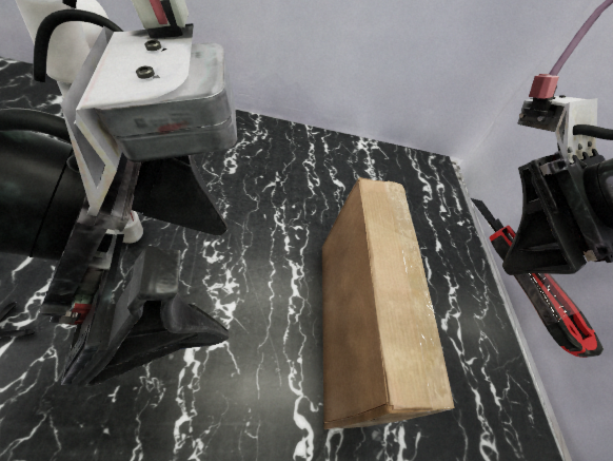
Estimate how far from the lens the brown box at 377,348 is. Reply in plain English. About 0.284 meters.
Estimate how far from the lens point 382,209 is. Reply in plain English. About 0.374 meters.
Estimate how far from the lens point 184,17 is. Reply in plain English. About 0.121 meters.
